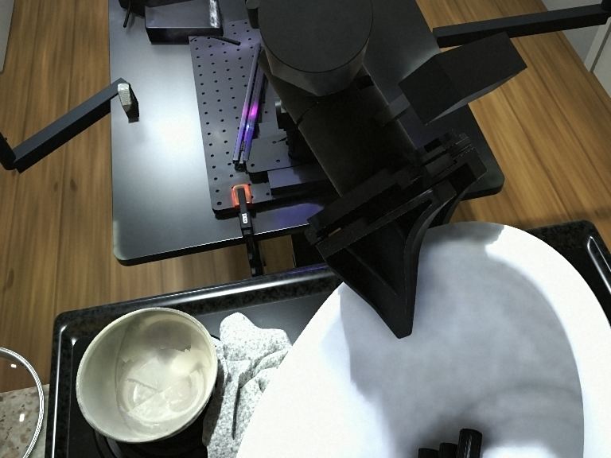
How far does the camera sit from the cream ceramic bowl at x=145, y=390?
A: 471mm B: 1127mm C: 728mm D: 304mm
C
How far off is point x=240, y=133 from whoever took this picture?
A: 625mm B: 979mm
B
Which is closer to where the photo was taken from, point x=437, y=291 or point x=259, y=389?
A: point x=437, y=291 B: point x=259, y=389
A
